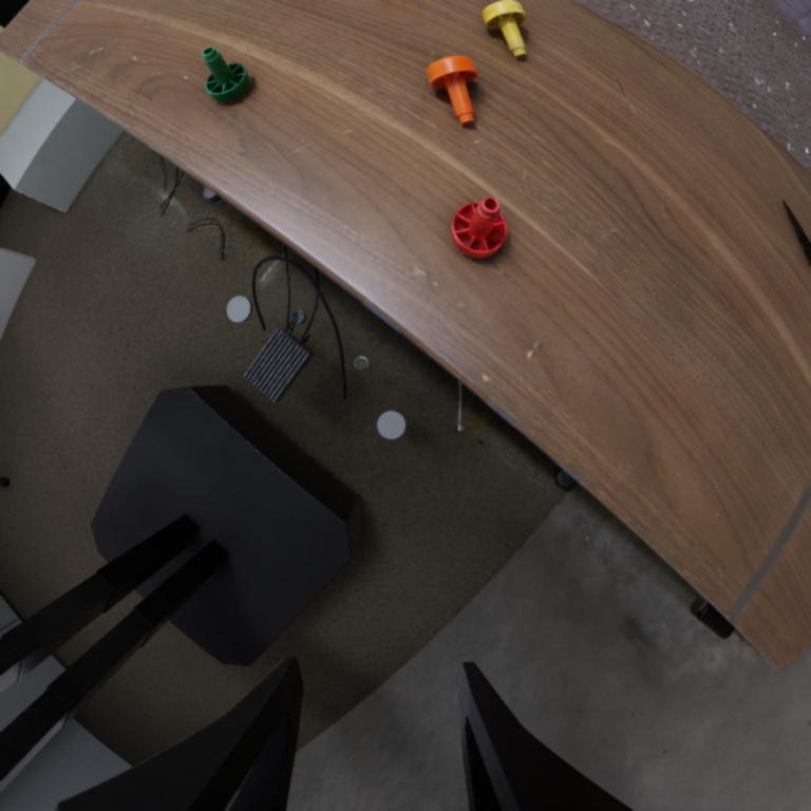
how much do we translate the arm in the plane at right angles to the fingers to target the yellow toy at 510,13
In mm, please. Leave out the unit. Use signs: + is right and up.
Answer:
86, 333
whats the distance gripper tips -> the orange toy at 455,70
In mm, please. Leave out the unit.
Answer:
314
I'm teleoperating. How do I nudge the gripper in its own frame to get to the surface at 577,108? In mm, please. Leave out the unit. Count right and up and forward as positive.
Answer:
137, 256, 208
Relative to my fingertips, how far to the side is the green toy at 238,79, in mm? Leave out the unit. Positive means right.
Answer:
-120
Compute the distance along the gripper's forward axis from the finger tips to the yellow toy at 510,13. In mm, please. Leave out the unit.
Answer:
193
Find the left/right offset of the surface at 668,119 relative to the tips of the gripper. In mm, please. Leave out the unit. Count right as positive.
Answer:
226
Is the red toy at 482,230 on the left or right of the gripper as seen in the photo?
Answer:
right
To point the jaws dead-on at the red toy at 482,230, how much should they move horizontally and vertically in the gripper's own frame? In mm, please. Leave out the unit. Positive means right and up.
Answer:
51, 139
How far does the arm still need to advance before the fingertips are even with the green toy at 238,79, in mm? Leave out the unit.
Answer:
203
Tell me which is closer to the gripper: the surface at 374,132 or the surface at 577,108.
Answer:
surface at 374,132
